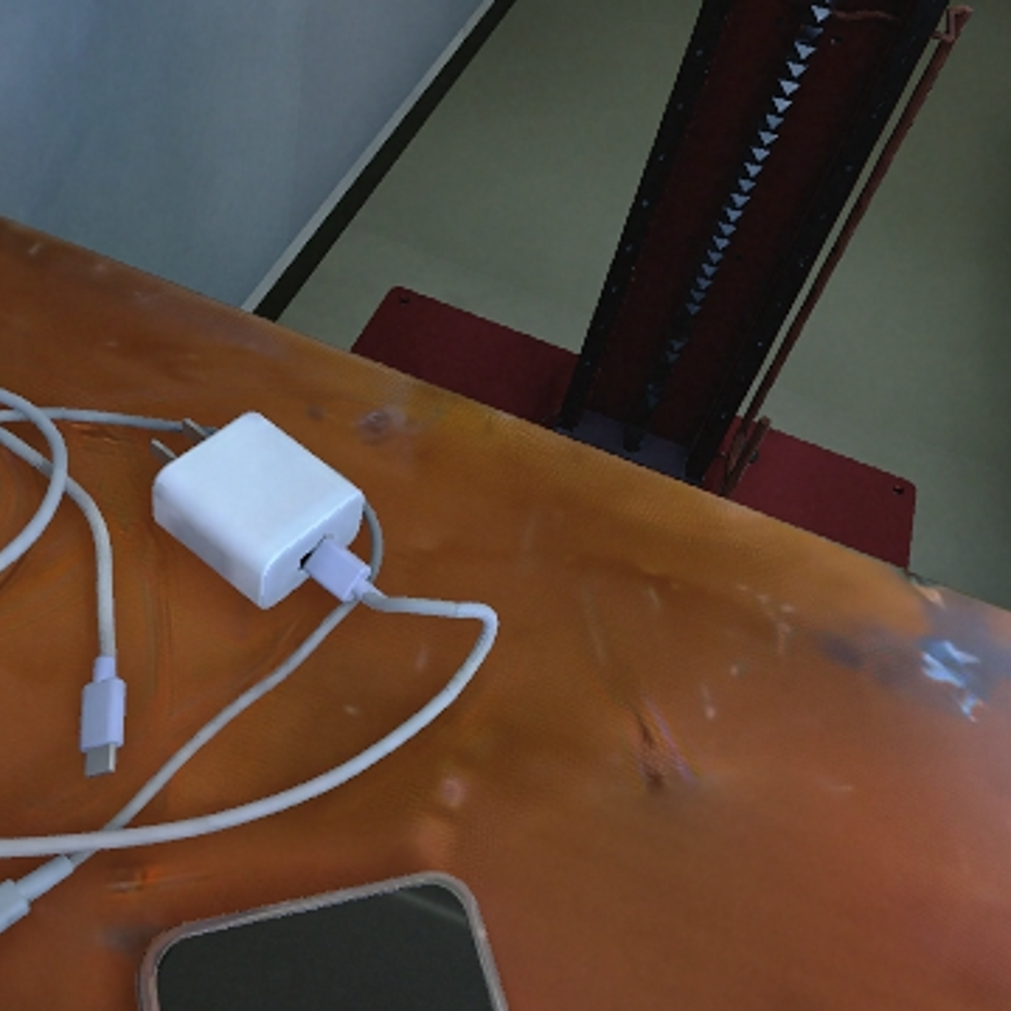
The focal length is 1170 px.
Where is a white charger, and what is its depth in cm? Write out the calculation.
Position in the image: (245, 529)
Edge pixels: (198, 555), (292, 441)
Apparent span = sqrt((292 - 198)^2 + (555 - 441)^2) = 148 px
Physical span: about 4.3 cm
Depth = focal length * physical span / apparent span = 1170 * 4.3 / 148 = 34.0 cm
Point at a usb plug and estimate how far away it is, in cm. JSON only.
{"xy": [335, 557], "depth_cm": 32.8}
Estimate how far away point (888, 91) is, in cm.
74.0
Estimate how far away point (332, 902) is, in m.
0.270
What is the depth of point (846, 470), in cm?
115.3
